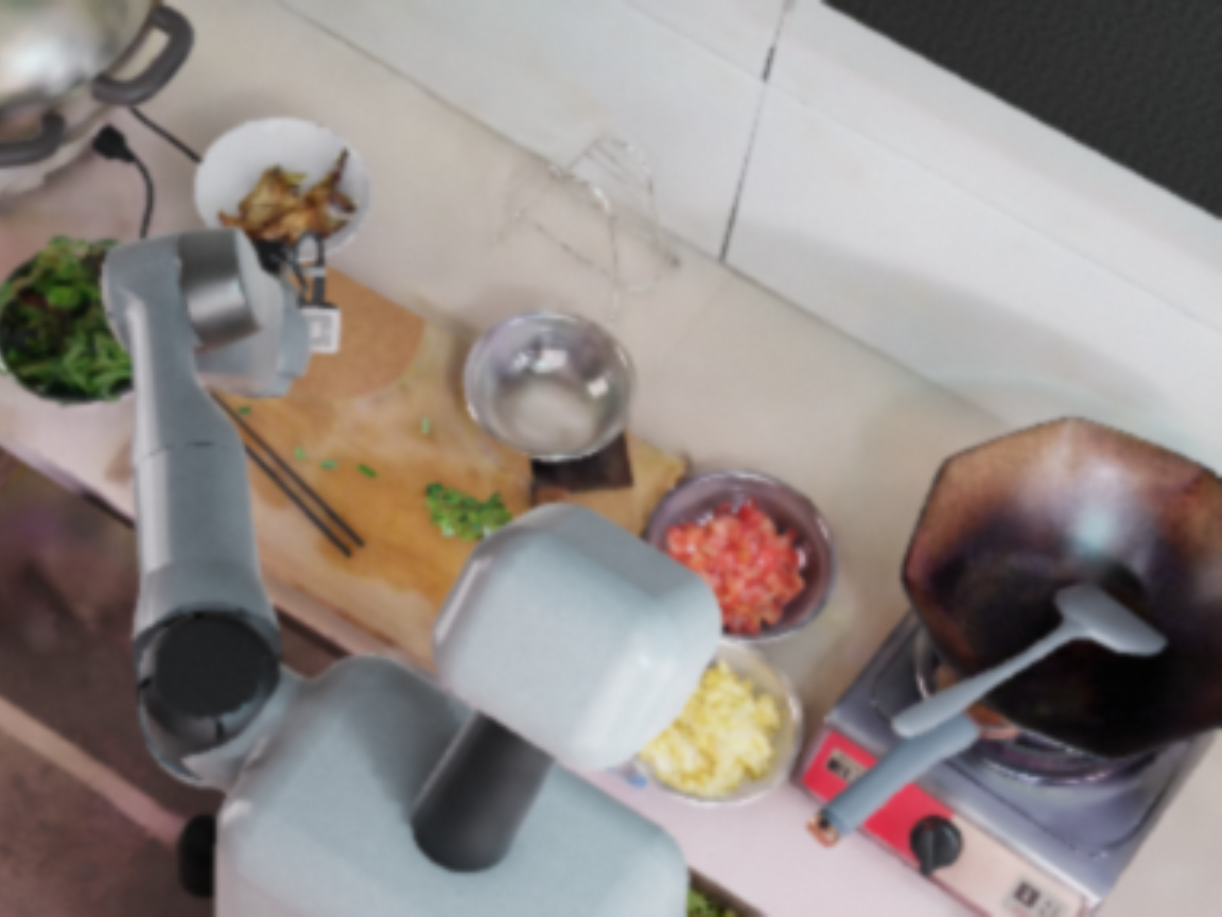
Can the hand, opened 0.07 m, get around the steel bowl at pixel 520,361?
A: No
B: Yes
A
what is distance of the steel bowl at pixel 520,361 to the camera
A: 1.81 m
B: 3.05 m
B
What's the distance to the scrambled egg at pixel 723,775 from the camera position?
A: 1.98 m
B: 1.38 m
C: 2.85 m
C
